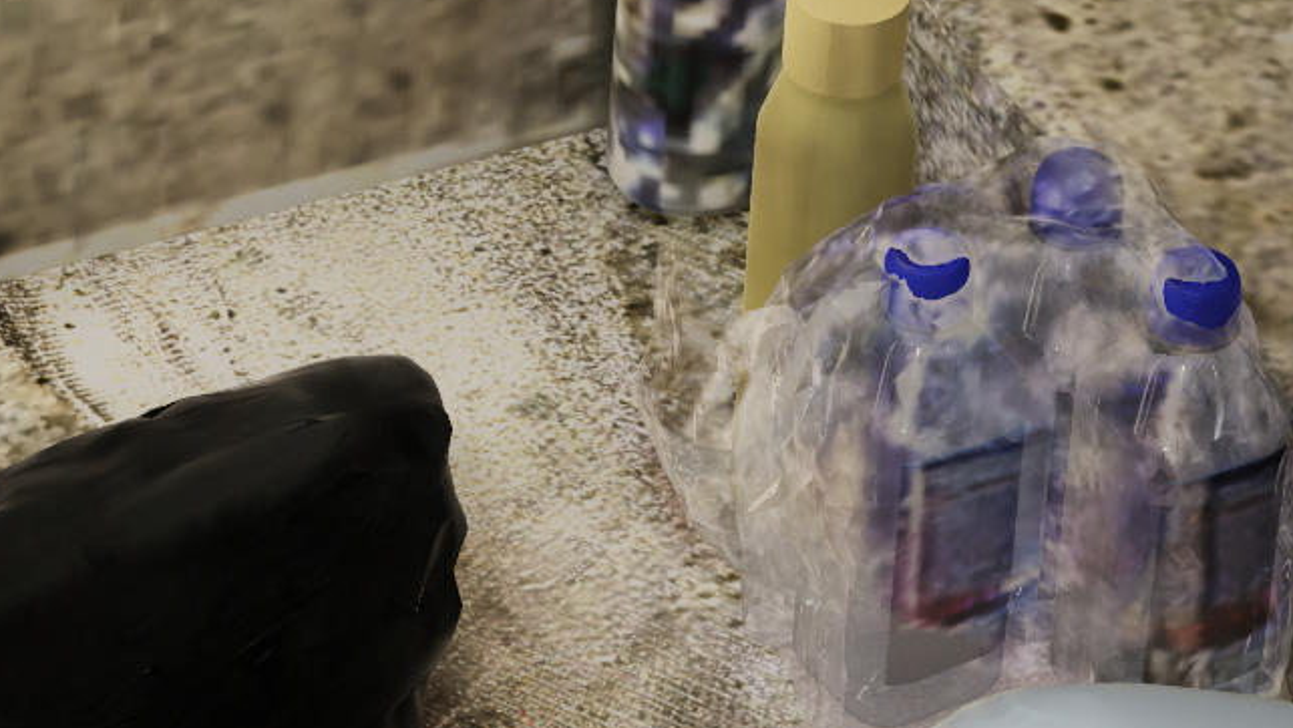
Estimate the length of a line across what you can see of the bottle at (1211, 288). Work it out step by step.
Actual span: about 2.7 cm
Opposite edges: (1176, 316), (1238, 269)
Apparent span = sqrt((1238 - 1176)^2 + (316 - 269)^2) = 78 px
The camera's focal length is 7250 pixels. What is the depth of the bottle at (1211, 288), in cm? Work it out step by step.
Distance = focal length * actual span / apparent span = 7250 * 2.7 / 78 = 251.0 cm
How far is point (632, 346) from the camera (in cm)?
263.8
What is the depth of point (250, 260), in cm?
266.8
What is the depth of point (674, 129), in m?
2.678
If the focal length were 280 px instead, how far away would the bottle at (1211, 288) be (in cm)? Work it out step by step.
Distance = focal length * actual span / apparent span = 280 * 2.7 / 78 = 9.7 cm
